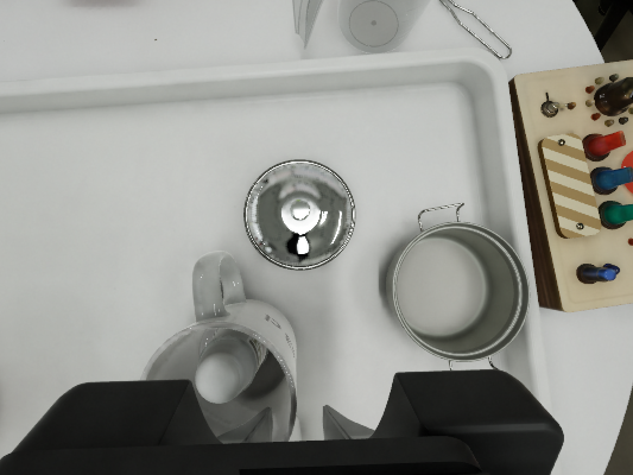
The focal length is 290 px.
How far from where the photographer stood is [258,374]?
232 millimetres

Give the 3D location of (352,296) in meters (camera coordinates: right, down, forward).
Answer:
(0.029, 0.050, 0.248)

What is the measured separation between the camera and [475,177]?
266mm

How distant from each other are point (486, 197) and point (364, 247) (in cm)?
11.3

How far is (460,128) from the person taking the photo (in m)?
0.270

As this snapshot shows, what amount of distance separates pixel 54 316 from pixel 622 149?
48.1 cm

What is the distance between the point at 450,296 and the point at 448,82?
18.9 cm

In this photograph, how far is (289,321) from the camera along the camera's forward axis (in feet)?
0.796

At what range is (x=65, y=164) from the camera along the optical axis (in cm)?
24.1

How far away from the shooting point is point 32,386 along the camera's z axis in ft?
0.734

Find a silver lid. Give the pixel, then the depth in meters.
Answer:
(318, 228), 0.241 meters

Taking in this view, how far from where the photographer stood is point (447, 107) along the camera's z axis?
271 mm

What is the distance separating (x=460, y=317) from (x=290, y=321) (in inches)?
5.57

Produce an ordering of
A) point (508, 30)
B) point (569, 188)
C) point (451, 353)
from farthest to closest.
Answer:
1. point (508, 30)
2. point (569, 188)
3. point (451, 353)

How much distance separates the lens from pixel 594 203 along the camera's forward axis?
24.1 centimetres

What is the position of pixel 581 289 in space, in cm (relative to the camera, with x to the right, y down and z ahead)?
(20.3, 4.0, 23.9)

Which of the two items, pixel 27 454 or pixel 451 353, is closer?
pixel 27 454

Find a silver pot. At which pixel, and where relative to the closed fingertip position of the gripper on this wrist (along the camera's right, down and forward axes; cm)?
(478,316), offset (14.3, -2.0, 10.9)
